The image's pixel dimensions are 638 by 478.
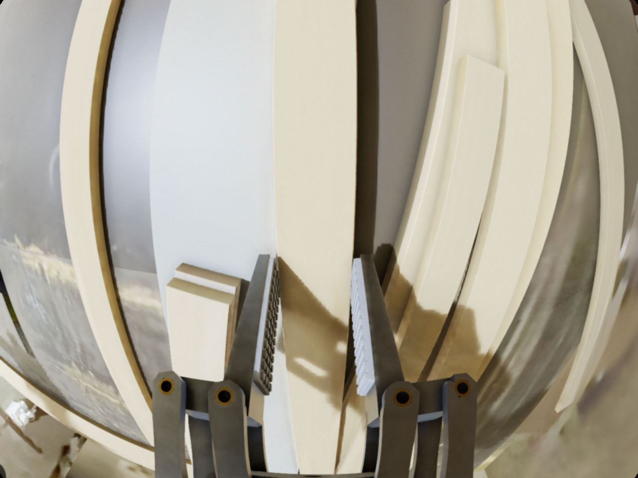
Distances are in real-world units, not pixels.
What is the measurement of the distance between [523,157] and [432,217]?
5.8 centimetres

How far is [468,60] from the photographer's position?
0.294 feet

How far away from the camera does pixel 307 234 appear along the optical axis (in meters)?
0.116

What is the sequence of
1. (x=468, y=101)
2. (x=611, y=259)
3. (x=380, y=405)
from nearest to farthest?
(x=380, y=405) < (x=468, y=101) < (x=611, y=259)

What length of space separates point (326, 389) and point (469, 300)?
0.320ft

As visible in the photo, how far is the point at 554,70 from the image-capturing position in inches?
3.67

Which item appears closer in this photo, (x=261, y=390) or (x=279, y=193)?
(x=261, y=390)

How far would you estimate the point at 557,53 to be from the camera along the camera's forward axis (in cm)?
8.9

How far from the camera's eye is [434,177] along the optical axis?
11.7cm

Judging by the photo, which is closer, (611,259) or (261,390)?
(261,390)

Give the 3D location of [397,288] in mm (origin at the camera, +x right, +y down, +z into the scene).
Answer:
(41, 25, 135)

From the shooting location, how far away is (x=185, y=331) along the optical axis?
123 mm

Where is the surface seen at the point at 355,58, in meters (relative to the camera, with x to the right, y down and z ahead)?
(0.014, -0.072, 0.092)

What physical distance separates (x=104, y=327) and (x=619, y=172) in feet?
1.416

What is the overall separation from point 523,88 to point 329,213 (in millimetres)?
115

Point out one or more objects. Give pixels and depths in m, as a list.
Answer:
- strip (308,67): 0.093 m

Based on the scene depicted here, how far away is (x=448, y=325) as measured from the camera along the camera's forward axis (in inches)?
6.14

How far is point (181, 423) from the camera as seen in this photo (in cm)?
6.1
